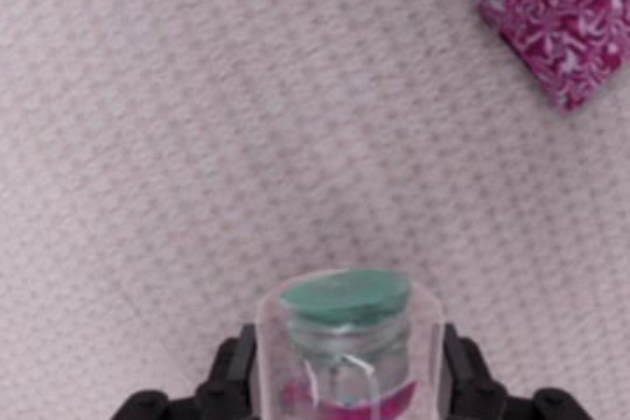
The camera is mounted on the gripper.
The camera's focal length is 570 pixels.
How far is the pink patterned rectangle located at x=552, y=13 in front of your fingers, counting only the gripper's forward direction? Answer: Estimated 4.5 cm.
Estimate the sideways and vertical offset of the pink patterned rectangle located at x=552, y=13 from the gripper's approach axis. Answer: To line the gripper up with the pink patterned rectangle located at x=552, y=13 in its own frame, it should move 7.8 cm right and 11.6 cm up.
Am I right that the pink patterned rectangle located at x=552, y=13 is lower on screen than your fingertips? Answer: No.
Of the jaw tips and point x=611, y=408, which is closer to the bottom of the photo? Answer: Point x=611, y=408 is closer to the bottom edge than the jaw tips.
